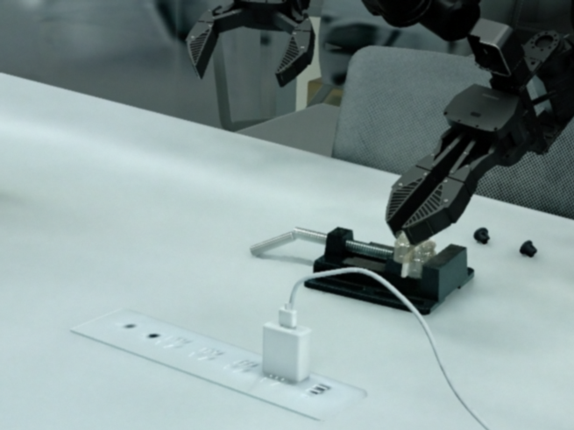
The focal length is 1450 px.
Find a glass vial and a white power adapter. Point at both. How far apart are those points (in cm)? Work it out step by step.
Glass vial: pixel (407, 255), depth ≈ 147.3 cm
White power adapter: pixel (282, 356), depth ≈ 135.1 cm
Offset in the image plane ≈ 14.7 cm
Depth offset = 147.3 − 135.1 = 12.2 cm
Distance = √(offset in the image plane² + depth offset²) = √(14.7² + 12.2²) = 19.1 cm
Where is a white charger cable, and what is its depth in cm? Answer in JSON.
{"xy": [284, 314], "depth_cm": 134.2}
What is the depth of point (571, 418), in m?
1.33
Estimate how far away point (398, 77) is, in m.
2.01
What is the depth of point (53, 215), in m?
1.73
